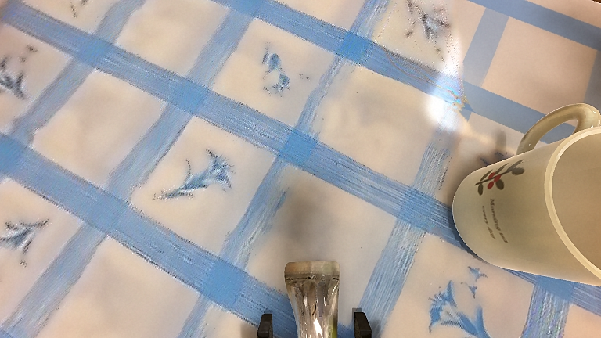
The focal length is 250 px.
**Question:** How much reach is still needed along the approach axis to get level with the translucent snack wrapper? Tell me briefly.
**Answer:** Close to 1.0 cm.

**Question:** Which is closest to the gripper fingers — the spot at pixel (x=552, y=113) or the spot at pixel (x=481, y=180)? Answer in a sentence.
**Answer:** The answer is the spot at pixel (x=481, y=180).

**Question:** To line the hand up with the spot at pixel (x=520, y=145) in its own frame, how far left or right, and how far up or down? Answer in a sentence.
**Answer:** You'd move 15.5 cm right and 12.6 cm up.

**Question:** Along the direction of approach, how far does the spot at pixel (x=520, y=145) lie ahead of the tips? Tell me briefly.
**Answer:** Looks like 2.7 cm.

